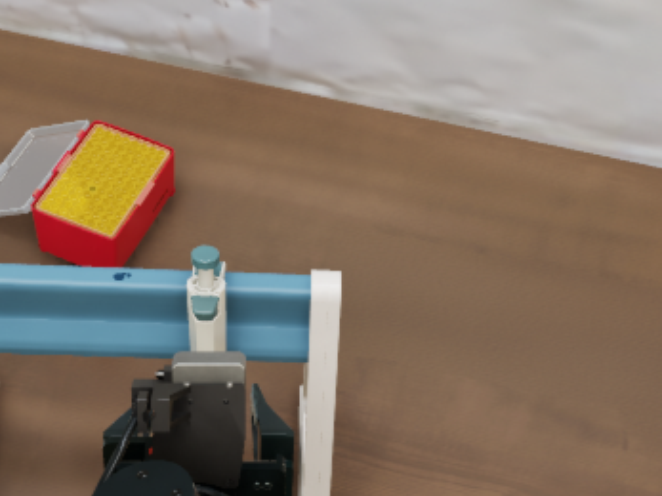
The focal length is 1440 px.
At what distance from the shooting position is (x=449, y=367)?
128.9cm

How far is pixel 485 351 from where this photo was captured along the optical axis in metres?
1.301

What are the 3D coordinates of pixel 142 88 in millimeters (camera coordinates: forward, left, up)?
(1477, 190, 160)

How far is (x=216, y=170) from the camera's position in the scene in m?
1.416

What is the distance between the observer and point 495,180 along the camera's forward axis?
1.430 metres

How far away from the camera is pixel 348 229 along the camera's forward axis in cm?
138.0

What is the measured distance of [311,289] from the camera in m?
0.992

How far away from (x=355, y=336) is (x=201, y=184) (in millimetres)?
228

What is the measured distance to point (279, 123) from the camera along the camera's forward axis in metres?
1.460

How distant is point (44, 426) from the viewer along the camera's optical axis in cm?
122.9

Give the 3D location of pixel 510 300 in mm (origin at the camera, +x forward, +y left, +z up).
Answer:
(1339, -168, -49)

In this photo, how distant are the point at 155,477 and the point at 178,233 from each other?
2.064ft

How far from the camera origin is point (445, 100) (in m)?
1.479

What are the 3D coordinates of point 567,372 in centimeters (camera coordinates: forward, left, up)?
(129.2, -21.5, -11.3)
